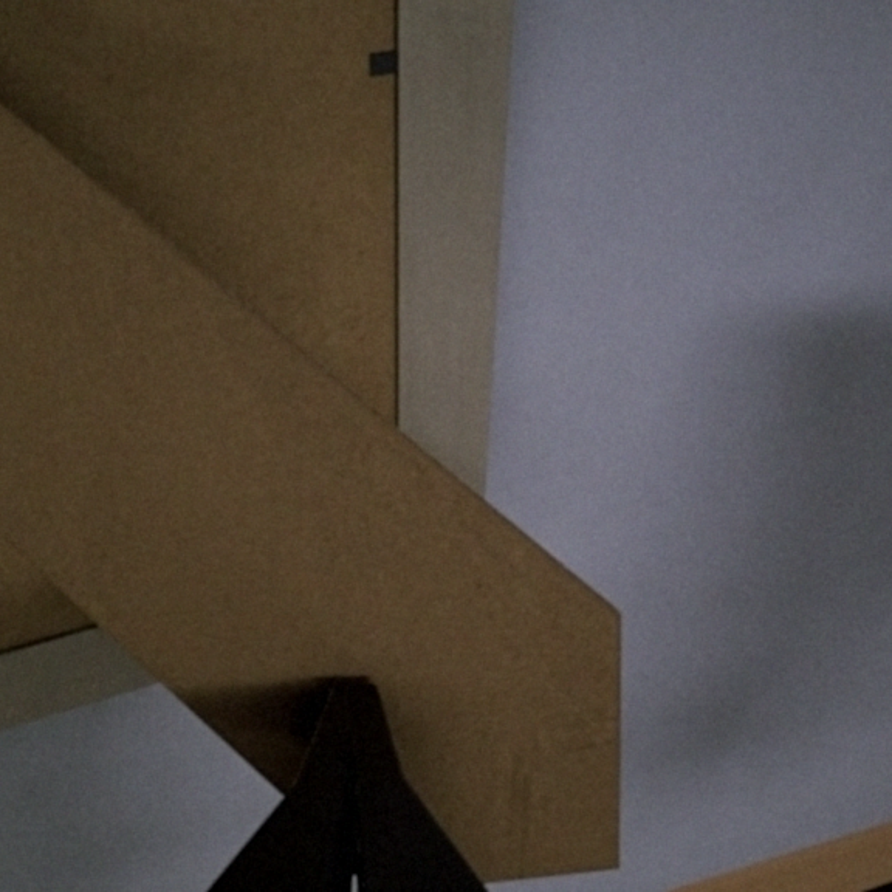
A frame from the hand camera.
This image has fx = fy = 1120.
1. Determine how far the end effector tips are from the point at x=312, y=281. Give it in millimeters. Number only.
88
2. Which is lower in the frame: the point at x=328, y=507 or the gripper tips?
The gripper tips
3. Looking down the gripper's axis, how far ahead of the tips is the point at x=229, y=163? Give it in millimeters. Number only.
42
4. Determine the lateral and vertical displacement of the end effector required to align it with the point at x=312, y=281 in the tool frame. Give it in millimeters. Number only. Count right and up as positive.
-9, 67
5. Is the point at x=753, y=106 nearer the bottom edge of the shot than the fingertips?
No
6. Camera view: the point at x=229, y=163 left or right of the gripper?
left
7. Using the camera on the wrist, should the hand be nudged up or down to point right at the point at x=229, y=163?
up
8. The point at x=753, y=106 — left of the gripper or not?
No
